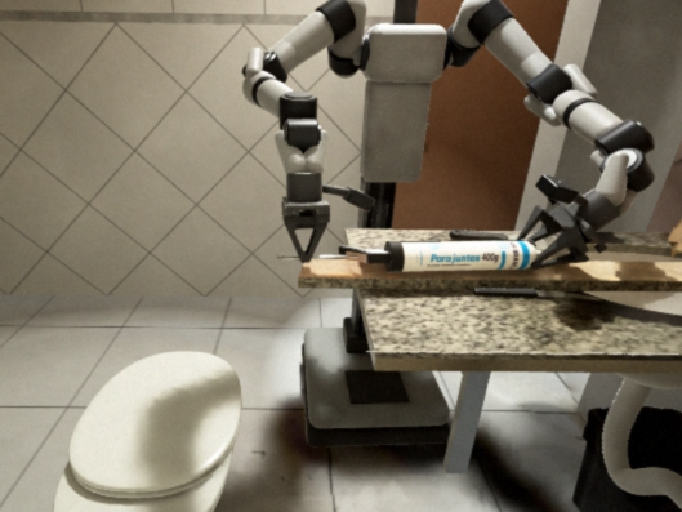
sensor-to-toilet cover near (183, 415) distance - 0.99 m
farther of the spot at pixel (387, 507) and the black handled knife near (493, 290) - the spot at pixel (387, 507)
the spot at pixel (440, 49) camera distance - 0.99 m
